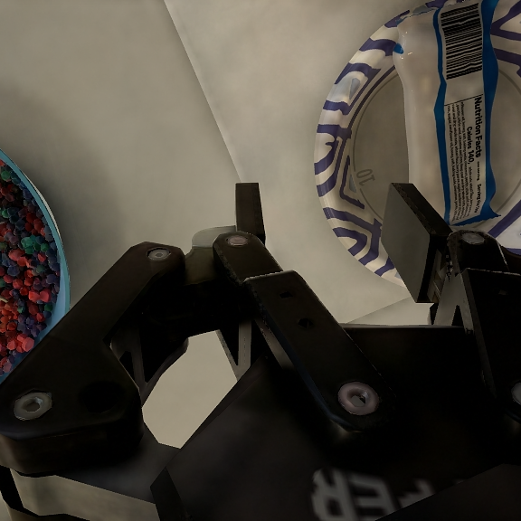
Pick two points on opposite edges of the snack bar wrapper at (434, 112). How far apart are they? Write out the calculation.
Physical size ≈ 4.2 cm
Edge pixels: (404, 113), (491, 112)
Size in the image = √((491 - 404)² + (113 - 112)²) = 87 px
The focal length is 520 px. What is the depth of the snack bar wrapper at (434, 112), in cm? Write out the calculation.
Distance = focal length × physical size / size in the image = 520 × 4.2 / 87 = 25.1 cm
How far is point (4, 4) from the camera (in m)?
0.281
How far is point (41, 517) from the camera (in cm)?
8.3
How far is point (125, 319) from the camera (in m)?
0.097
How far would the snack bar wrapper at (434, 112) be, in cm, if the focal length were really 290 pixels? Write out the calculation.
Distance = focal length × physical size / size in the image = 290 × 4.2 / 87 = 14.0 cm
